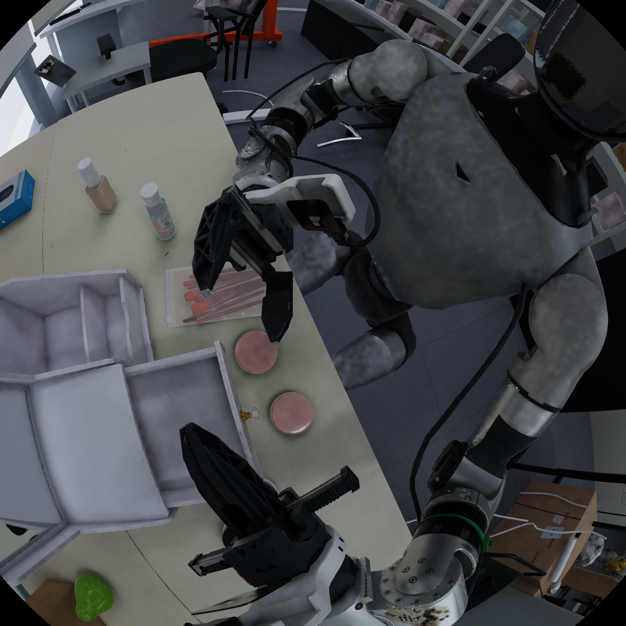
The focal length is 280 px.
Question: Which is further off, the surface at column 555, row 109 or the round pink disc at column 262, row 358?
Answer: Given the surface at column 555, row 109 and the round pink disc at column 262, row 358, the farther one from the lens is the round pink disc at column 262, row 358.

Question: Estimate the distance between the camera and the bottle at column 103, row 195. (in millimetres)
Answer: The bottle at column 103, row 195 appears at a camera distance of 312 millimetres.

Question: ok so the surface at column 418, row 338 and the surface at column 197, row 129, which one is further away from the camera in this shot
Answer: Out of the surface at column 418, row 338 and the surface at column 197, row 129, the one further from the camera is the surface at column 418, row 338.

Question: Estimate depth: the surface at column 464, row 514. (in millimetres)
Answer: The range from the camera to the surface at column 464, row 514 is 158 millimetres.

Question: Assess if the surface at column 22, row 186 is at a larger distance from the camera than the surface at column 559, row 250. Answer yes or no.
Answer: yes

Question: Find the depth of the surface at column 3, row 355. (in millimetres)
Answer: The distance between the lens and the surface at column 3, row 355 is 179 millimetres.

